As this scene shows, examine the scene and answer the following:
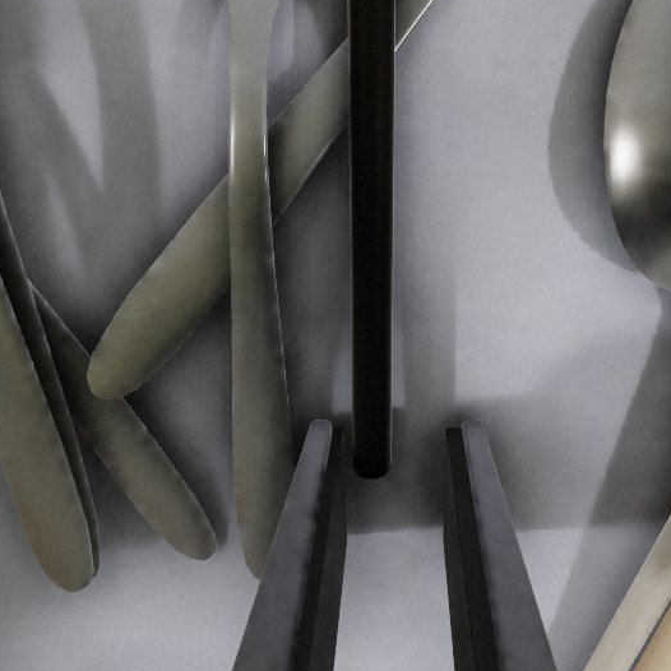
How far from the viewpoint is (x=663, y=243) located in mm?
92

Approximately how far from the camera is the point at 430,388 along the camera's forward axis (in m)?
0.122

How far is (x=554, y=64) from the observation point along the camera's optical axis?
0.091 m

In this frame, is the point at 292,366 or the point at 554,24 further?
the point at 292,366

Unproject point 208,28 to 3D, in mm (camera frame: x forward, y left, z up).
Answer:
(94, 21, 51)

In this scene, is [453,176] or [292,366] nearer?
[453,176]

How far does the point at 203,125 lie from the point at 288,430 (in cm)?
5.8

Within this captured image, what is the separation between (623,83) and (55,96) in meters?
0.094

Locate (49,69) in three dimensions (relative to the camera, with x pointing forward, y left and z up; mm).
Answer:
(100, 47, 45)

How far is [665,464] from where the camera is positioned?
0.125m

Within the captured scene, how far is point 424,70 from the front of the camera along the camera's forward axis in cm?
9.3

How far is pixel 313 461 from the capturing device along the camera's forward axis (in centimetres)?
11.5

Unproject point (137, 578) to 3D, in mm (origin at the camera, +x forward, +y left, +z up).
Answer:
(151, 42, -51)

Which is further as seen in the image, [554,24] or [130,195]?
[130,195]

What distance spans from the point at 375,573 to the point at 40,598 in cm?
7.5

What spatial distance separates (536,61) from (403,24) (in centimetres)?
2.3

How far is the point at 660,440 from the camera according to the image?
4.83 inches

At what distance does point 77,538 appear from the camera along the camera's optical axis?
0.426 ft

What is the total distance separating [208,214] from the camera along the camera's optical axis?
9.9 cm

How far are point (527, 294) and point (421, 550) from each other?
0.209 ft

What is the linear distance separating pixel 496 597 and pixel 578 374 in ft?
0.157
